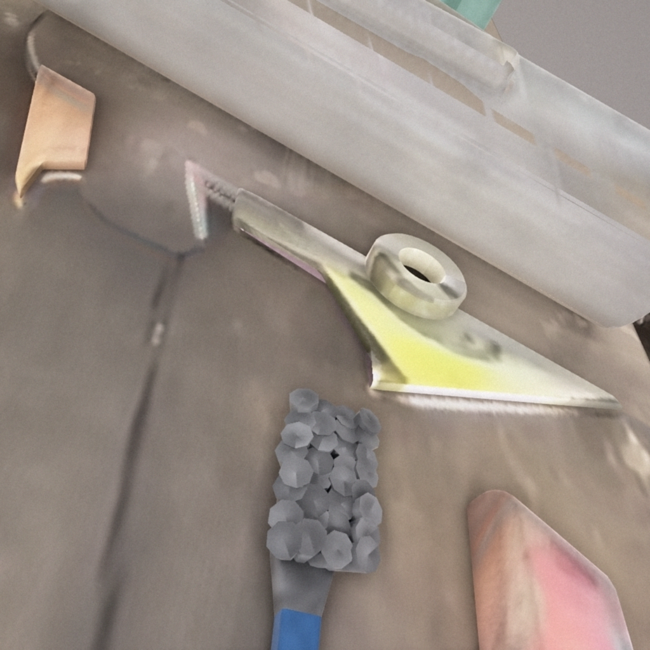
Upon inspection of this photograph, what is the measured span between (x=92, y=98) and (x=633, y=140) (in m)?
0.14

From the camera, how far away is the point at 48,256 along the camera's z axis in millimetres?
122

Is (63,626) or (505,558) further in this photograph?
(505,558)

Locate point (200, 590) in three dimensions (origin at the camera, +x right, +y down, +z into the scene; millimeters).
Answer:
(-19, 41, 91)

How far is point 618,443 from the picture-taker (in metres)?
0.15

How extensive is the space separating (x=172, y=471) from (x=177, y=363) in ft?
0.08

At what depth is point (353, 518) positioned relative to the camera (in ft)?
0.31

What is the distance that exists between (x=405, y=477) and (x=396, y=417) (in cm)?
1.4

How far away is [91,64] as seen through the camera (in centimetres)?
17.4

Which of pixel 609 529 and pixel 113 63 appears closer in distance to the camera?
pixel 609 529

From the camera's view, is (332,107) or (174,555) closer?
(174,555)

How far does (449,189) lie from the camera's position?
0.506 ft

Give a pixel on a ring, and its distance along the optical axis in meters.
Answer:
(430, 296), 0.145 meters

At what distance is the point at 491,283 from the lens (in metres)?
0.18

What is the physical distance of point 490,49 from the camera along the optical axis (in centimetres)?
13.8

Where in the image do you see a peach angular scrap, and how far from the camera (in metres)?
(47, 128), 0.144 metres

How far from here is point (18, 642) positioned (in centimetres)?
7.8

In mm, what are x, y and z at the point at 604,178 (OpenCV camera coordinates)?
(69, -36, 145)

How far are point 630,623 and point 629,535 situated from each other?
21 millimetres
